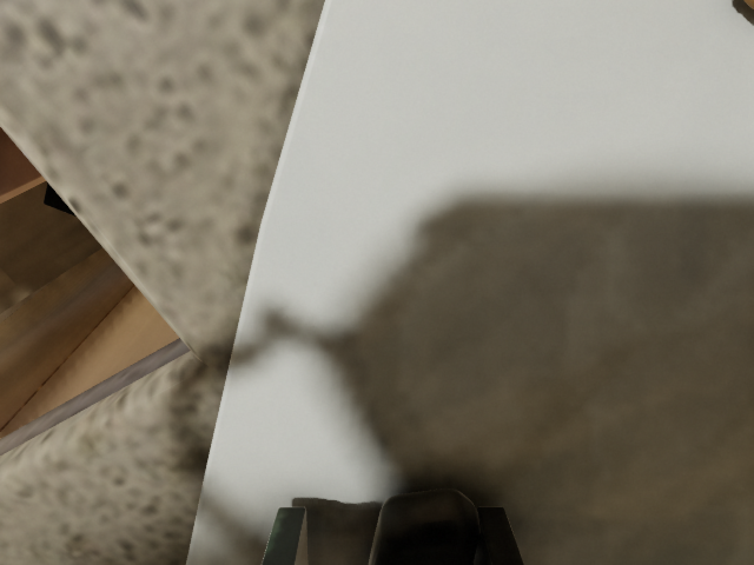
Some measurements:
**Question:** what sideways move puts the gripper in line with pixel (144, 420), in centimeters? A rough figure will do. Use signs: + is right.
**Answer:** -6

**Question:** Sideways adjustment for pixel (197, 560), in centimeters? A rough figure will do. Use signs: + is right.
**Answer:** -5

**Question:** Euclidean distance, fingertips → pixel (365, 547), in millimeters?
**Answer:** 12

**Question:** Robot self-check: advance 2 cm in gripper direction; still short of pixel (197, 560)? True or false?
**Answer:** false

